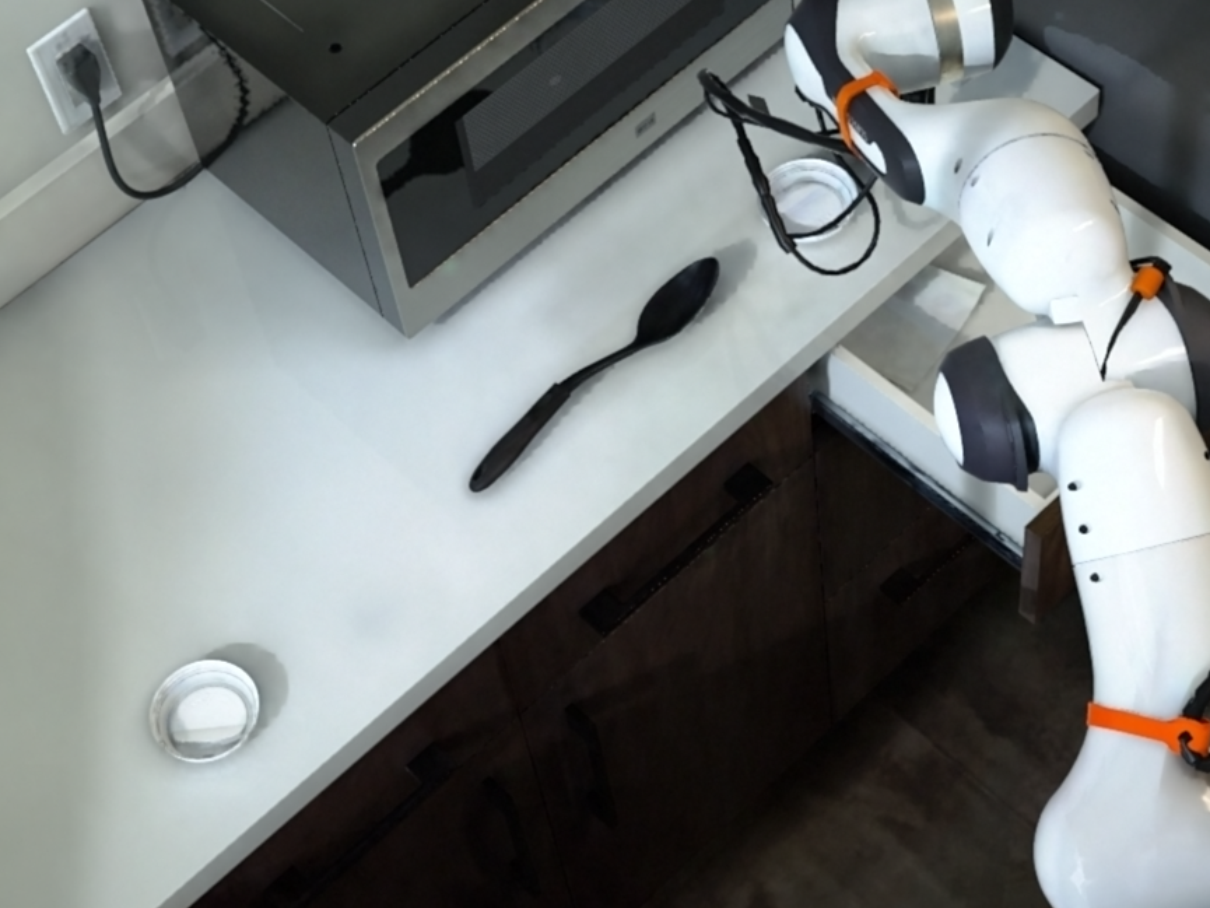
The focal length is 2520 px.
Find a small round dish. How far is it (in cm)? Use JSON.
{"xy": [210, 683], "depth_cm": 213.9}
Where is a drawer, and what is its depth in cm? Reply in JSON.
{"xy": [905, 612], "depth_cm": 285.4}
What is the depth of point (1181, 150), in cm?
236.9
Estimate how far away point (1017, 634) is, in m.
3.047
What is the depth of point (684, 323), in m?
2.255
